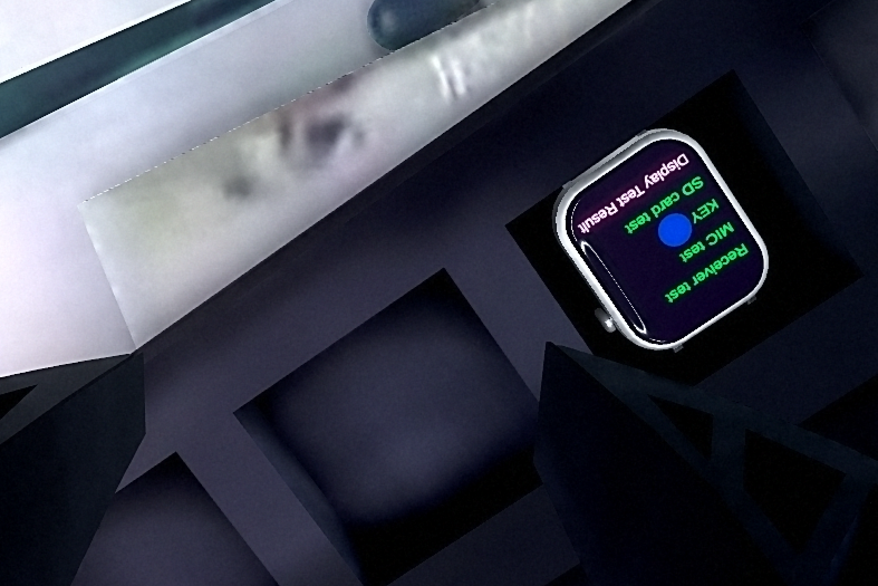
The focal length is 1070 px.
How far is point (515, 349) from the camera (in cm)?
23.1
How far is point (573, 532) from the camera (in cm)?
11.3
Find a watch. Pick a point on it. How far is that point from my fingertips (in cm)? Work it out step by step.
Where the fingertips would meet: at (338, 397), depth: about 12.4 cm
Watch: at (672, 236), depth: about 23.6 cm
Ahead = object depth - fingertip depth = 23.6 - 12.4 = 11.2 cm
Right of the fingertips: about 7.7 cm
Down from the fingertips: about -2.2 cm
Total distance = sqrt(ahead^2 + right^2 + down^2) = sqrt(11.2^2 + 7.7^2 + (-2.2)^2) = 13.8 cm
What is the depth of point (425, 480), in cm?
26.0
